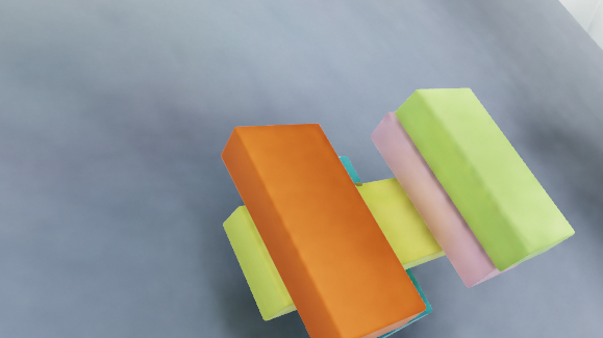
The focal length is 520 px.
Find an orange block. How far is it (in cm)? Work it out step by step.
Pixel: (333, 237)
Edge pixels: (269, 124), (376, 337)
Span in pixels = sqrt((376 - 269)^2 + (337 - 124)^2) = 238 px
Actual span ≈ 6.2 cm
Distance from the camera = focal length * actual span / span in pixels = 520 * 6.2 / 238 = 13.5 cm
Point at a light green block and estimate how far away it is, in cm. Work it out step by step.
Pixel: (483, 171)
Edge pixels: (428, 89), (539, 254)
Span in pixels = sqrt((539 - 428)^2 + (254 - 89)^2) = 199 px
Actual span ≈ 6.3 cm
Distance from the camera = focal length * actual span / span in pixels = 520 * 6.3 / 199 = 16.5 cm
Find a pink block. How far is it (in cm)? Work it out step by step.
Pixel: (387, 132)
Edge pixels: (373, 131), (494, 276)
Span in pixels = sqrt((494 - 373)^2 + (276 - 131)^2) = 189 px
Actual span ≈ 6.3 cm
Distance from the camera = focal length * actual span / span in pixels = 520 * 6.3 / 189 = 17.3 cm
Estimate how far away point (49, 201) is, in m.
0.155
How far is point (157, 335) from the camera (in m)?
0.149
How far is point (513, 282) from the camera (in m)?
0.251
